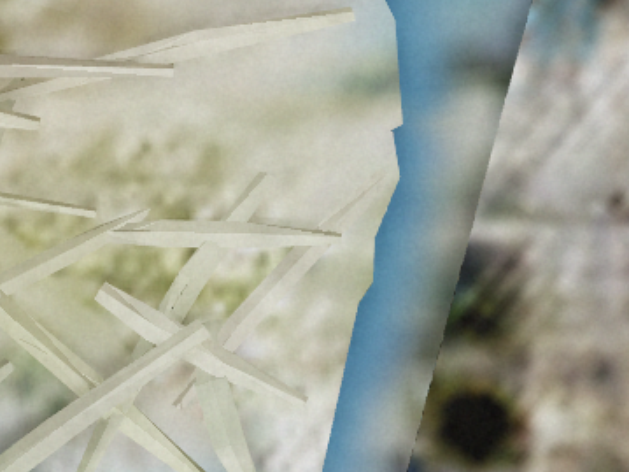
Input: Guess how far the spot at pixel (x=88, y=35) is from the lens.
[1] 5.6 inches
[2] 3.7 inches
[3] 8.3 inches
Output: 3
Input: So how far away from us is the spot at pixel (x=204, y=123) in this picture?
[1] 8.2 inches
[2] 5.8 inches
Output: 1
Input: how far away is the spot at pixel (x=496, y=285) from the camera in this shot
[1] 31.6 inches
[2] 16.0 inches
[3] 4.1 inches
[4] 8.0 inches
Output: 4
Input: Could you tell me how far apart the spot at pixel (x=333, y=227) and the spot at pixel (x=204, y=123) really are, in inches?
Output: 0.6 inches
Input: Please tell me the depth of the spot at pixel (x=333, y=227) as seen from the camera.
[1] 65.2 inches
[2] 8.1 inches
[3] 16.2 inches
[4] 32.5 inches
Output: 2
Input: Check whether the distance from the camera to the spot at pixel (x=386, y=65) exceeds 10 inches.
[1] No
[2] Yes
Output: 1
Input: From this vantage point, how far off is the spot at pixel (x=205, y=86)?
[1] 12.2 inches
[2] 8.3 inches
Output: 2
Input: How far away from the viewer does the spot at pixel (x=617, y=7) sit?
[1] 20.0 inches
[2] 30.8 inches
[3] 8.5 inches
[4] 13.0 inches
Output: 3
